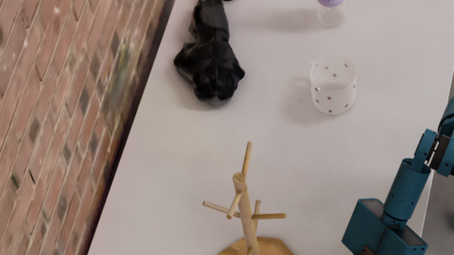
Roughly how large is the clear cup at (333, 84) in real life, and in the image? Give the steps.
Physical size ≈ 11.8 cm
Edges: (333, 54), (333, 114)
Size in pixels = 114 − 54 = 60 px
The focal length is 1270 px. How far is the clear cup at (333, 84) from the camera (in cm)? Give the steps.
Depth = focal length × physical size / size in pixels = 1270 × 11.8 / 60 = 249.8 cm
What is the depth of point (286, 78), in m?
2.582
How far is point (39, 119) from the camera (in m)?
2.109
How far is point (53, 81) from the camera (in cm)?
215.4
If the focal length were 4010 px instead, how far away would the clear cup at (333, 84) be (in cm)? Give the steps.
Depth = focal length × physical size / size in pixels = 4010 × 11.8 / 60 = 788.6 cm
